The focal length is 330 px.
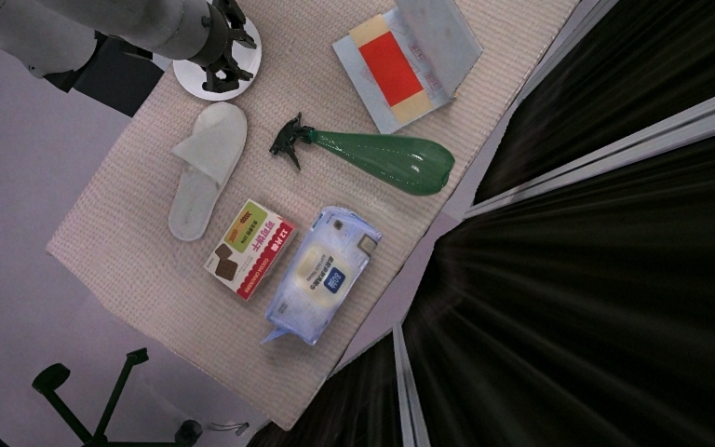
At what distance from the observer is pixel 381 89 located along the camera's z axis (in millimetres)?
613

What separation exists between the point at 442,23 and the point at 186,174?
51.7 centimetres

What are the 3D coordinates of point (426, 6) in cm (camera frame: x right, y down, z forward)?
(10.8, -33.7, 52.0)

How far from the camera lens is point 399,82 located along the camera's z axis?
611 mm

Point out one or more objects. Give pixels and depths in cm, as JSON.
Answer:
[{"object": "blue tissue pack", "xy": [344, 235], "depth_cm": 51.1}, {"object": "booklet", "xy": [426, 28], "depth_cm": 54.3}, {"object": "green spray bottle", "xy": [420, 159], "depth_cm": 51.1}, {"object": "white slipper", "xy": [214, 143], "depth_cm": 62.8}]

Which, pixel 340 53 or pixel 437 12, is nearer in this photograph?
pixel 437 12

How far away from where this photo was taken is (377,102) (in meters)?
0.613

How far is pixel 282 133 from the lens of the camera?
2.000 ft

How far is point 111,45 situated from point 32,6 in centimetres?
13.0

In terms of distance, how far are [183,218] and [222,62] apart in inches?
11.88

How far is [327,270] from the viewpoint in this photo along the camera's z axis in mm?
514

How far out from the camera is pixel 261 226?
1.884 feet

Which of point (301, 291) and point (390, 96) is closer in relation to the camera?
point (301, 291)

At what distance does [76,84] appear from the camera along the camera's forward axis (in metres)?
0.676

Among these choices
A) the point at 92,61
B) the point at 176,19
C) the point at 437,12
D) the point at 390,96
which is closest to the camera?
the point at 176,19

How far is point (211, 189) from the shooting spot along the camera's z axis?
63.1 cm

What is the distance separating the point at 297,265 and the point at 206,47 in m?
0.312

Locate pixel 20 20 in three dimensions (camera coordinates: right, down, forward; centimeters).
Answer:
(-55.7, -33.6, 55.2)
